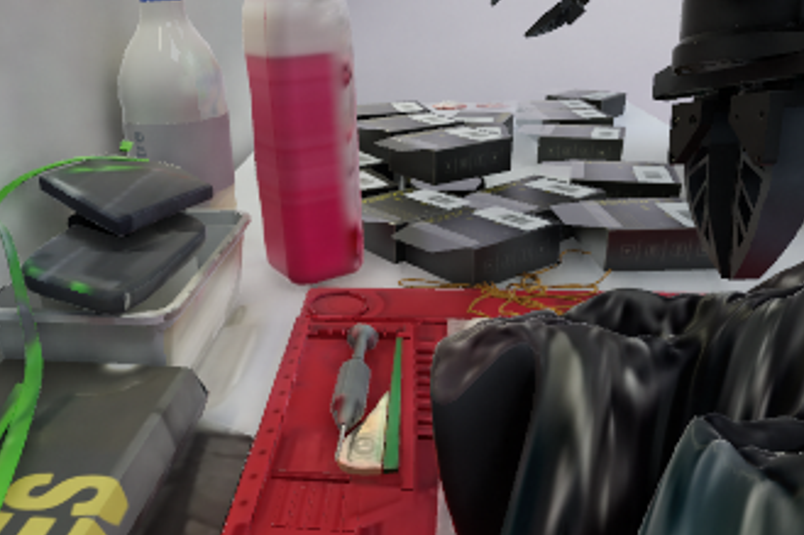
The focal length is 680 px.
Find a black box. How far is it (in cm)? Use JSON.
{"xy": [619, 223], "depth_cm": 49.7}
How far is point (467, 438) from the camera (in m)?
0.22
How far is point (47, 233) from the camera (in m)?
0.42
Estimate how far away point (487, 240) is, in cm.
48.0
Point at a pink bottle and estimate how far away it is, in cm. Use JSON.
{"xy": [326, 208], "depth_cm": 48.7}
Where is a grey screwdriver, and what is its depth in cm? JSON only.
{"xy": [345, 394], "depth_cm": 33.3}
